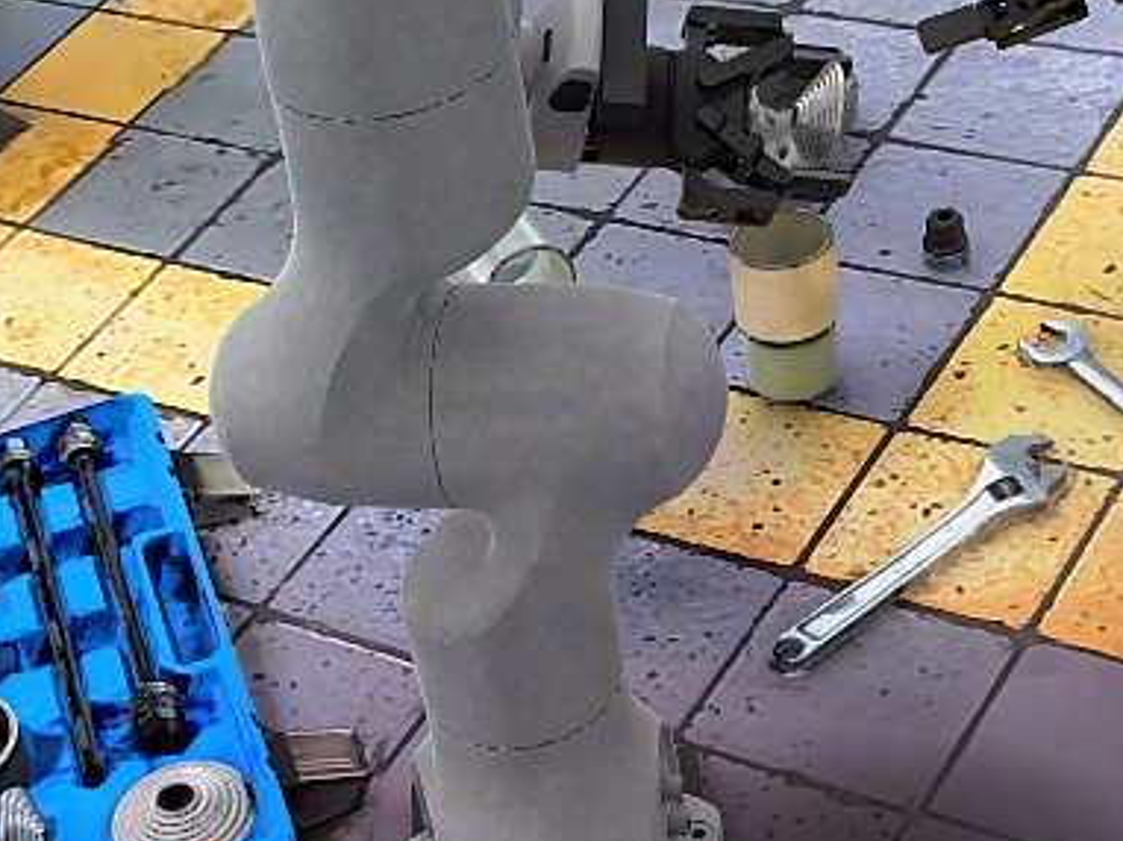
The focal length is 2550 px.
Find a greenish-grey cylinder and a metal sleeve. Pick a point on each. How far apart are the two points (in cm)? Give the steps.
Greenish-grey cylinder: at (795, 363), depth ≈ 169.6 cm
Metal sleeve: at (759, 260), depth ≈ 171.0 cm
Offset in the image plane ≈ 7.4 cm
Depth offset = 171.0 − 169.6 = 1.4 cm
Distance = √(offset in the image plane² + depth offset²) = √(7.4² + 1.4²) = 7.5 cm
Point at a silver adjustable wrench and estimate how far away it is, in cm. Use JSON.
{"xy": [986, 507], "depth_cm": 160.1}
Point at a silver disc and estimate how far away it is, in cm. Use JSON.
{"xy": [821, 104], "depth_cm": 154.9}
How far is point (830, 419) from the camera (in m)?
1.709
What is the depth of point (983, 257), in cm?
180.3
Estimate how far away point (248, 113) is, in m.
2.143
